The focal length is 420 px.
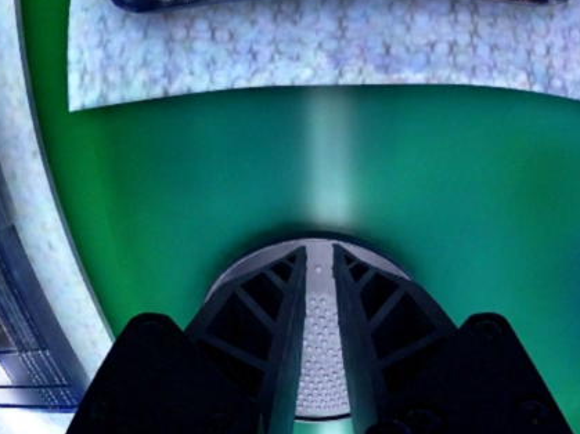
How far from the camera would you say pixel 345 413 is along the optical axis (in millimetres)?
190

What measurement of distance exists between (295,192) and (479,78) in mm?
79

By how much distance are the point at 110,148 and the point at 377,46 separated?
0.345 ft

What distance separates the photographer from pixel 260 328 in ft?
0.244

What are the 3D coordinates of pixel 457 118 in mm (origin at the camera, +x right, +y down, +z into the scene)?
(60, -37, 142)

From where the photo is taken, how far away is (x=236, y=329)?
0.085 meters

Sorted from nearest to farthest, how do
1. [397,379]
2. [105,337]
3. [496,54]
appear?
[397,379] < [496,54] < [105,337]

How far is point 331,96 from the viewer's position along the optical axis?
0.143 m

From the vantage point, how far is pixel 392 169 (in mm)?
151

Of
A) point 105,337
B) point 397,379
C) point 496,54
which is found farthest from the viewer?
point 105,337

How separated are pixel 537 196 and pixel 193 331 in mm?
144

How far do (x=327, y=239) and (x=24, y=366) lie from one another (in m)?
0.179

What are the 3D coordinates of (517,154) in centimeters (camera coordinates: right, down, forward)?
(8.6, -2.6, 14.4)

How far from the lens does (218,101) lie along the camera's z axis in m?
0.146

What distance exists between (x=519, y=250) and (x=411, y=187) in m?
0.057

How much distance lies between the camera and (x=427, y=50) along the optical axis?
12.9cm

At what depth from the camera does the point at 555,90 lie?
0.129 meters

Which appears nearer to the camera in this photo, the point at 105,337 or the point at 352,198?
the point at 352,198

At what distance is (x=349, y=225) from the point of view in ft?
0.525

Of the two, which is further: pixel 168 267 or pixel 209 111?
pixel 168 267

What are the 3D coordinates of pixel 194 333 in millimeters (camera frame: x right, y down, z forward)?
(-17, 20, 69)

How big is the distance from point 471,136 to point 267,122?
7.4cm

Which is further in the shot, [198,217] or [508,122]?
[198,217]
